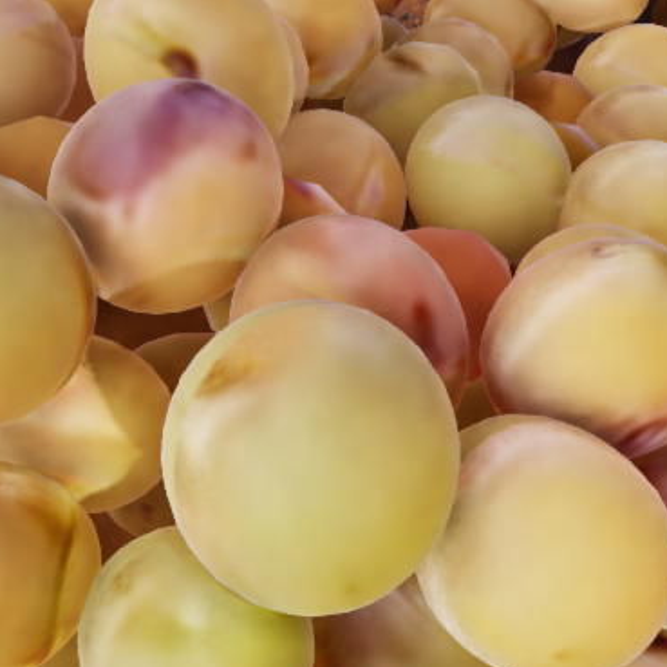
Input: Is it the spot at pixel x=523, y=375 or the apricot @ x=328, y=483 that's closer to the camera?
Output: apricot @ x=328, y=483
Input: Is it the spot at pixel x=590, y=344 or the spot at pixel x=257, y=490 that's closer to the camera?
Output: spot at pixel x=257, y=490
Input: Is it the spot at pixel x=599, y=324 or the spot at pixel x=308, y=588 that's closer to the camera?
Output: spot at pixel x=308, y=588
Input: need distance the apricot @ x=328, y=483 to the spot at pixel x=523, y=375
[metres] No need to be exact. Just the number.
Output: 0.05
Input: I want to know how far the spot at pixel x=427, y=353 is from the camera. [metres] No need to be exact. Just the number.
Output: 0.22
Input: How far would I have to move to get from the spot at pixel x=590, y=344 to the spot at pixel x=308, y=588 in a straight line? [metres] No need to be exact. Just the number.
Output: 0.06
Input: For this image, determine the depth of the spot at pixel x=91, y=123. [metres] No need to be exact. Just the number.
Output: 0.22
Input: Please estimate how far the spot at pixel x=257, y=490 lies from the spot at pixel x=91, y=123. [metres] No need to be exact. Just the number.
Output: 0.08
